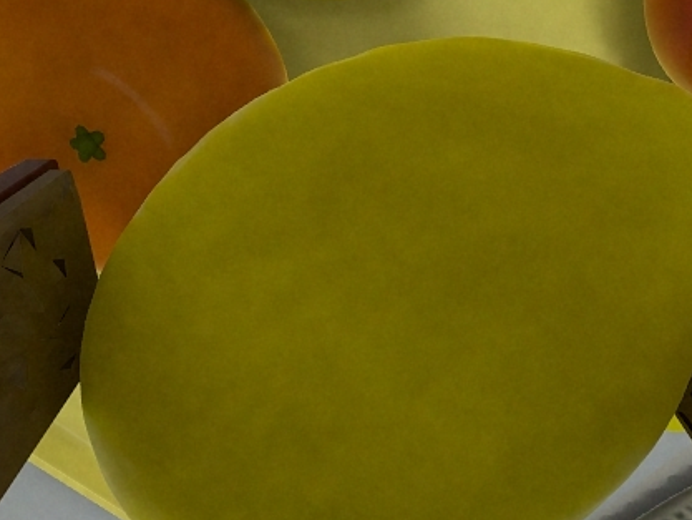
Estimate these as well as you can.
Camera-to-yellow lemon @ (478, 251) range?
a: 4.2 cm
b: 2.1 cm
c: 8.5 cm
a
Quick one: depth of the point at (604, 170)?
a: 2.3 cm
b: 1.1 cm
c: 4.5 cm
c
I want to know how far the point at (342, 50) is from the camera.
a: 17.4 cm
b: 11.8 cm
a
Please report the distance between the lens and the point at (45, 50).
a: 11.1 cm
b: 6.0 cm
a
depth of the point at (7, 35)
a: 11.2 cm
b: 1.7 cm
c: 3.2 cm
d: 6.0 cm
a
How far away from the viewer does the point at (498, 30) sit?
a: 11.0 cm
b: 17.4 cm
b
